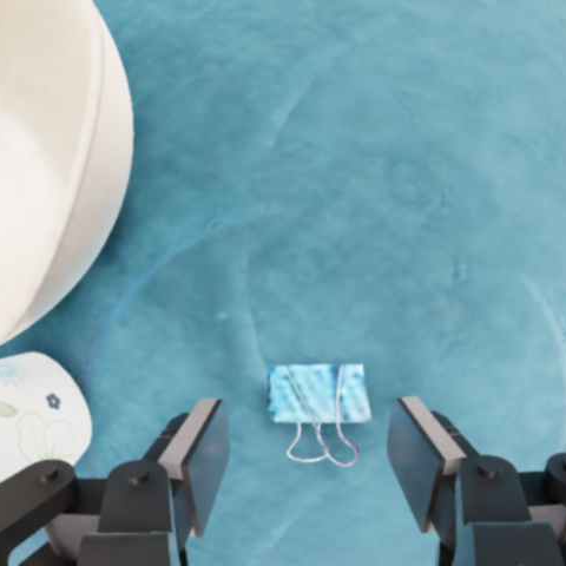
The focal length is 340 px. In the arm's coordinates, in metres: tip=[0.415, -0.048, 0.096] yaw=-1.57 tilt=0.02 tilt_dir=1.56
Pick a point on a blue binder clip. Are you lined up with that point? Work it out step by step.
Blue binder clip: pixel (337, 381)
Going straight down, the gripper lands at: (309, 416)
Offset right in the picture ≈ 0.009 m
Offset up in the picture ≈ 0.010 m
Picture right, in the arm's axes = (cos(yaw), sin(yaw)) = (cos(-1.57), sin(-1.57)) = (0.001, -1.000)
Picture up, in the arm's axes = (-sin(yaw), cos(yaw)) = (1.000, 0.001)
Move = offset right × picture right + offset up × picture up = 0.009 × (0.001, -1.000) + 0.010 × (1.000, 0.001) = (0.010, -0.009) m
New position = tip + move = (0.415, -0.048) + (0.010, -0.009) = (0.425, -0.057) m
Distance to move = √(0.010² + (-0.009)²) = 0.013 m
Lined up (within 0.02 m)? 0.013 < 0.02, so yes
